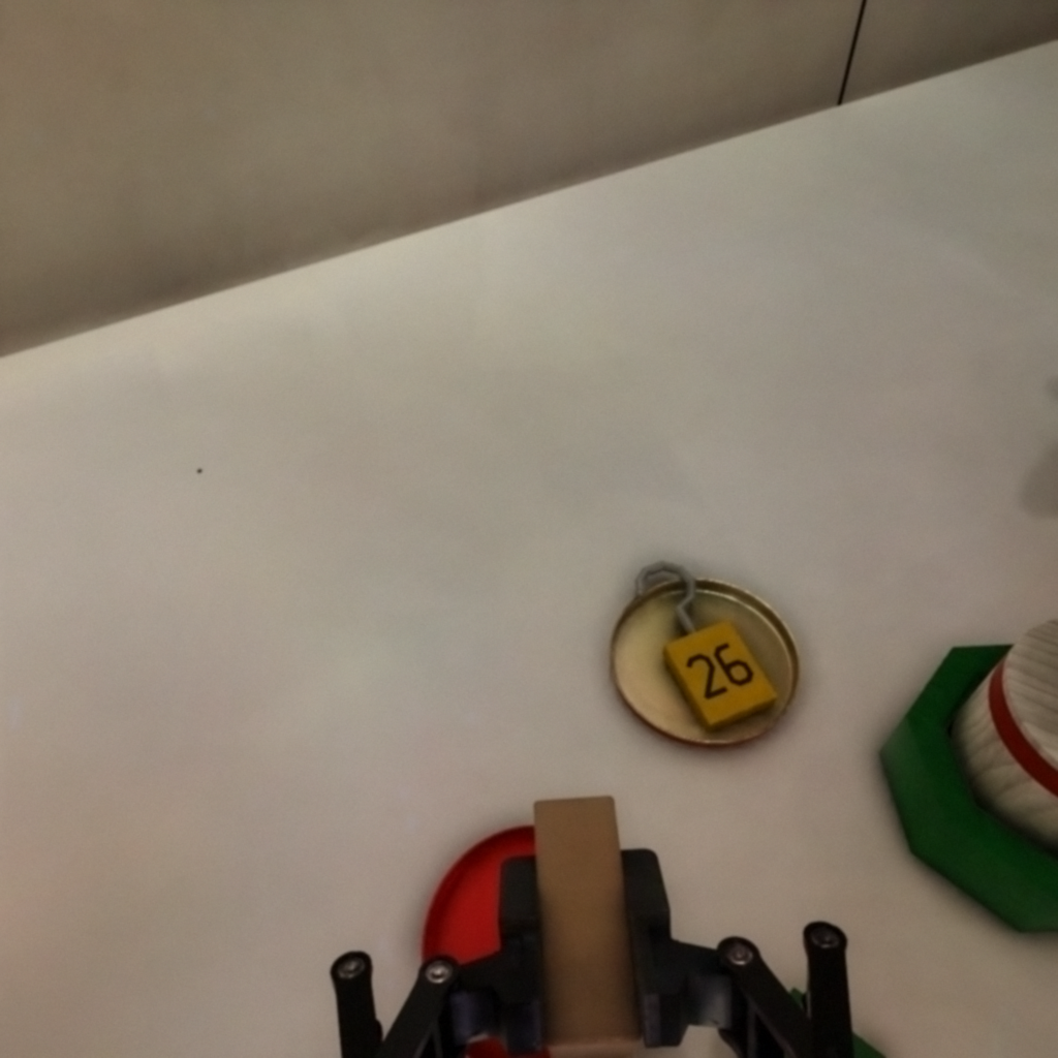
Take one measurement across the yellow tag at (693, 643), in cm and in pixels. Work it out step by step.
True span ~ 2.7 cm
Edge pixels: (665, 659), (730, 623)
Span in the image = sqrt((730 - 665)**2 + (659 - 623)**2) = 74 px
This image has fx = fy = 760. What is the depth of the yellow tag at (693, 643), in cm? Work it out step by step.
Depth = focal length * true span / span in the image = 760 * 2.7 / 74 = 27.7 cm
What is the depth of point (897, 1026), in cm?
20.1
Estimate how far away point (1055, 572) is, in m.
0.289
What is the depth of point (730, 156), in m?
0.520
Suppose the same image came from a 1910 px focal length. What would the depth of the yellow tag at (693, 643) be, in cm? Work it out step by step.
Depth = focal length * true span / span in the image = 1910 * 2.7 / 74 = 69.7 cm
